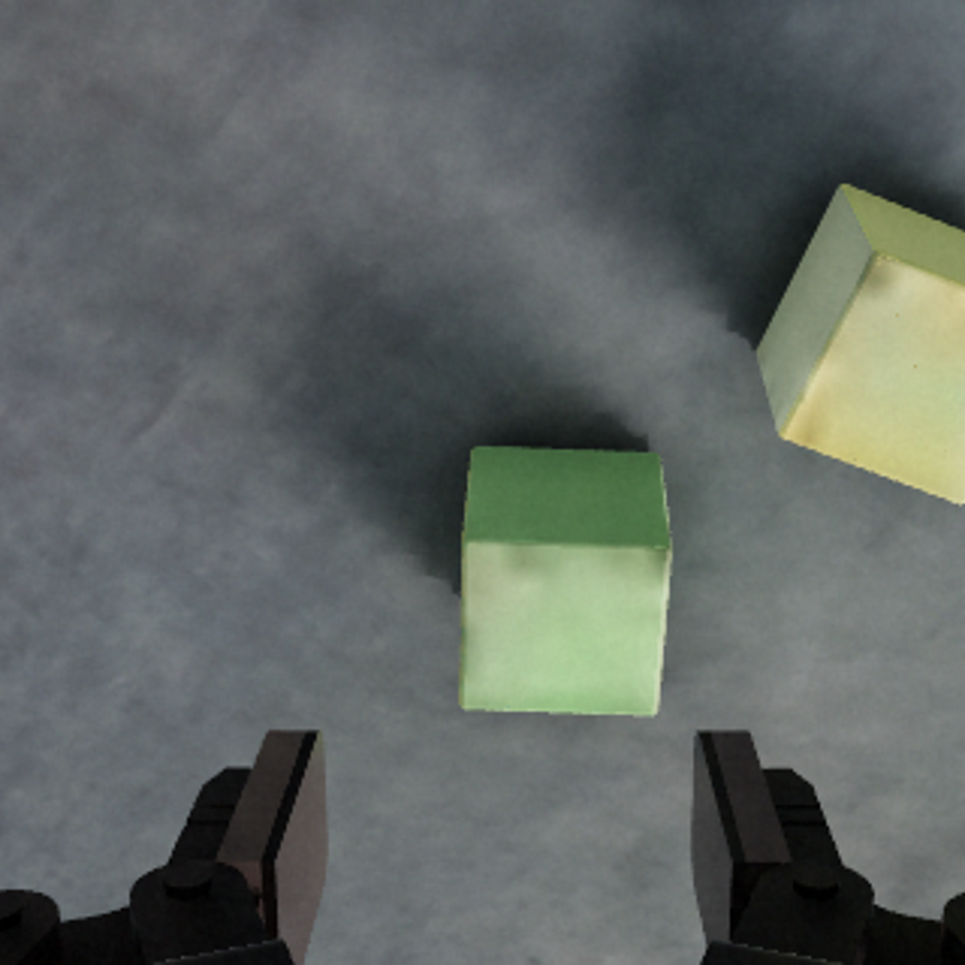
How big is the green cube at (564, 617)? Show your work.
True size ≈ 4.8 cm
Endpoints: (561, 711), (570, 449)
Size in the image = √((570 - 561)² + (711 - 449)²) = 262 px
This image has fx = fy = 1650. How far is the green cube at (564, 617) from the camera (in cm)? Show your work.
Depth = focal length × true size / size in the image = 1650 × 4.8 / 262 = 30.2 cm
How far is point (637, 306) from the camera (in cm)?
29.3
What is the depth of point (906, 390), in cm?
26.2
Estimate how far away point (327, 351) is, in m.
0.297
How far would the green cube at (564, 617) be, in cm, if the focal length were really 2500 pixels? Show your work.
Depth = focal length × true size / size in the image = 2500 × 4.8 / 262 = 45.8 cm
